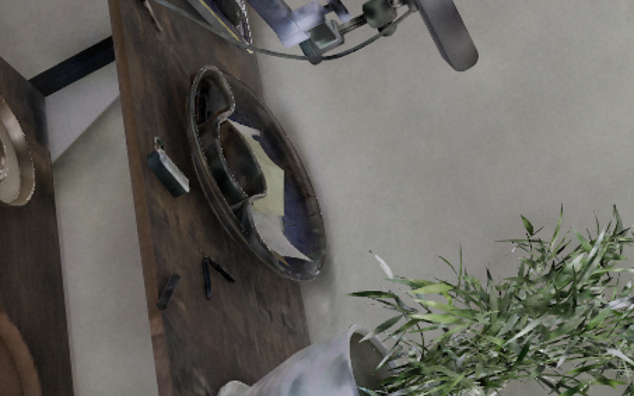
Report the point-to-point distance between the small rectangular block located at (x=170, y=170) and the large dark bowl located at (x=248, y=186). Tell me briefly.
It's about 0.6 feet.
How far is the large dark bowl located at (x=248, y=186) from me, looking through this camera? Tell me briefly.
Approximately 7.3 feet.
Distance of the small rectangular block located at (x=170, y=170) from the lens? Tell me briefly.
It's about 6.7 feet away.
